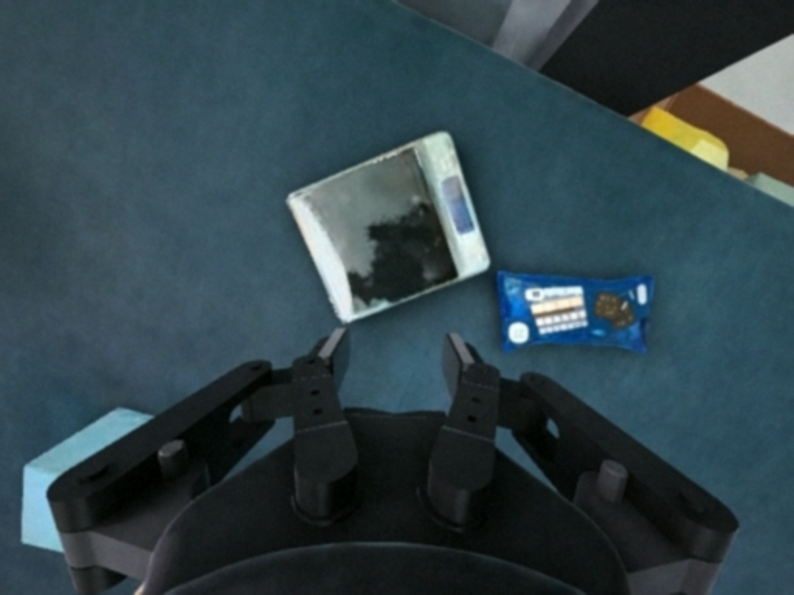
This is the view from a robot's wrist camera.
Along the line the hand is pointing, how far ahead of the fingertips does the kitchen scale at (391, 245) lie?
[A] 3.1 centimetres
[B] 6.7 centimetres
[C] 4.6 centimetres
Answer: [B] 6.7 centimetres
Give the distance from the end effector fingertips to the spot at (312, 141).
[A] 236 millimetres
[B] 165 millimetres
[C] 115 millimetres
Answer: [B] 165 millimetres
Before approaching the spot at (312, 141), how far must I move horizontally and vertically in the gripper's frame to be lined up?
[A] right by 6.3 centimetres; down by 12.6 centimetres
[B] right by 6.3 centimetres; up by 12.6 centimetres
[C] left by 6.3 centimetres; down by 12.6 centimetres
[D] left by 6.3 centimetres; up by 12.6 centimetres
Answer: [D] left by 6.3 centimetres; up by 12.6 centimetres
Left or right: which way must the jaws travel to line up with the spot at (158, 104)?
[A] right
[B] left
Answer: [B] left
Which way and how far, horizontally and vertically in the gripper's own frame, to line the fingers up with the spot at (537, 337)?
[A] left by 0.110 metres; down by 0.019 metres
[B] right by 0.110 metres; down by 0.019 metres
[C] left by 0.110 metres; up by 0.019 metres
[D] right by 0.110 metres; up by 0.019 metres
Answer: [B] right by 0.110 metres; down by 0.019 metres
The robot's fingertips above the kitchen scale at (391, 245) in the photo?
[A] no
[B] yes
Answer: [A] no
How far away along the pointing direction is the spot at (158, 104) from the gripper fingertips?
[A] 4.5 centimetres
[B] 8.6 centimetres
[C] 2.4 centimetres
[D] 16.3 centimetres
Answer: [B] 8.6 centimetres
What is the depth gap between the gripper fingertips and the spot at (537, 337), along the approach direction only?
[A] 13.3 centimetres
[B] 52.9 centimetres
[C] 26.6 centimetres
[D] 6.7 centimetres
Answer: [D] 6.7 centimetres
